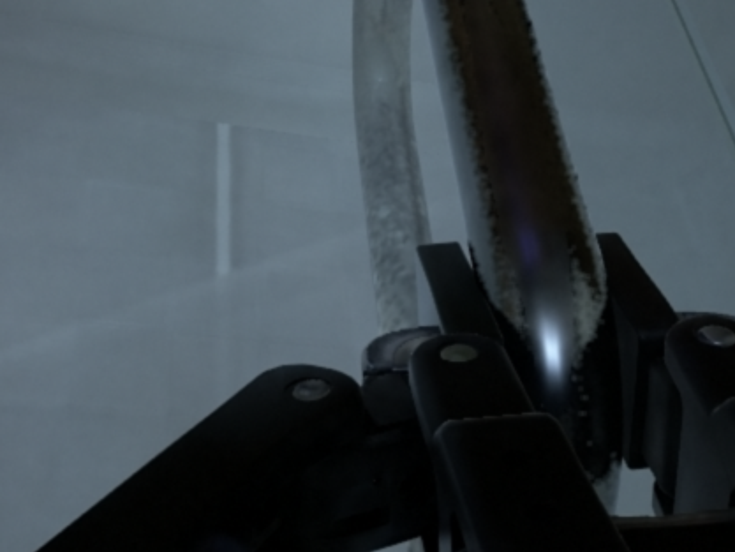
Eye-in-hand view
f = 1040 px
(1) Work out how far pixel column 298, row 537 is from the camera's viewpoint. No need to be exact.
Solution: roughly 12 cm
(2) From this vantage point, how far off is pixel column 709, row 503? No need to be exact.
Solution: roughly 11 cm
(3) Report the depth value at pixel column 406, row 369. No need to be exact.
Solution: roughly 14 cm
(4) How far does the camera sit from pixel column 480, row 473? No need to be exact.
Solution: roughly 9 cm
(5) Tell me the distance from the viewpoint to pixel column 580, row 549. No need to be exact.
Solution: roughly 8 cm
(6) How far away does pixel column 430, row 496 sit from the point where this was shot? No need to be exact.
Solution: roughly 13 cm
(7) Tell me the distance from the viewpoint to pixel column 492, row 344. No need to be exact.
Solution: roughly 13 cm
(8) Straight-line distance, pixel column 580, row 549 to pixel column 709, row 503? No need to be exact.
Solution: roughly 3 cm
